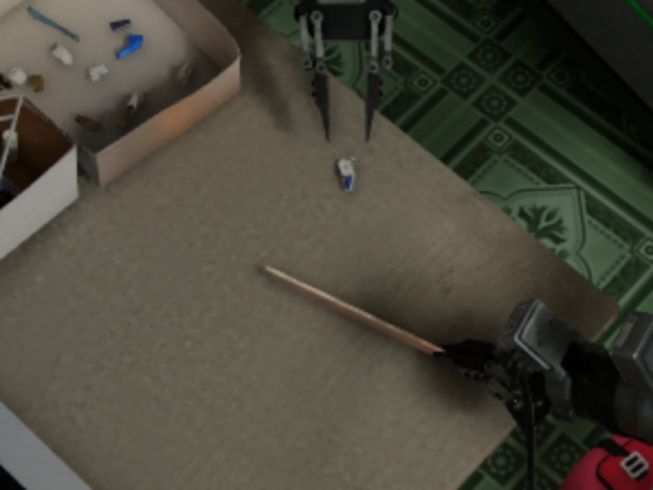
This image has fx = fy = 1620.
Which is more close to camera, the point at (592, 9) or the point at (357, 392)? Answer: It looks like the point at (357, 392) is nearer.
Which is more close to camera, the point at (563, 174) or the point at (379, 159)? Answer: It looks like the point at (379, 159) is nearer.
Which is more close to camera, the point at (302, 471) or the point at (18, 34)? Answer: It looks like the point at (302, 471) is nearer.
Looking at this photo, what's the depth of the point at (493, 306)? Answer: It's roughly 1.4 m from the lens.
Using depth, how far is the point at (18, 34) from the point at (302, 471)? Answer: Straight line: 0.5 m.
